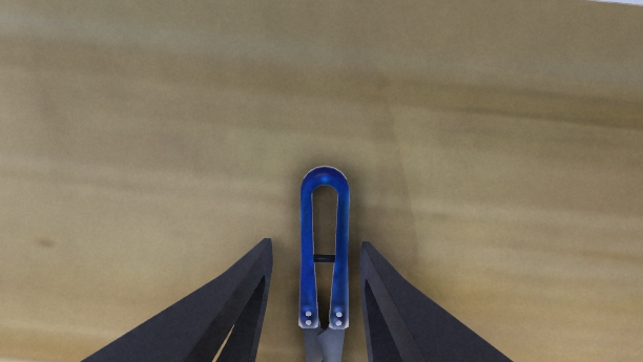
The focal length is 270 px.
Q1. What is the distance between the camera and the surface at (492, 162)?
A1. The camera is 0.113 m from the surface at (492, 162).

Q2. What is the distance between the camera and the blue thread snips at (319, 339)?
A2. The camera is 0.127 m from the blue thread snips at (319, 339).

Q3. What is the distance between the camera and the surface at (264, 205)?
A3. The camera is 0.120 m from the surface at (264, 205).

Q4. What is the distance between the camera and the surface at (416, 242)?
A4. The camera is 0.122 m from the surface at (416, 242).

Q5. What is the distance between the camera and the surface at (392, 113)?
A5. The camera is 0.110 m from the surface at (392, 113).

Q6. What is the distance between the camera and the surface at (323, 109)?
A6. The camera is 0.110 m from the surface at (323, 109).

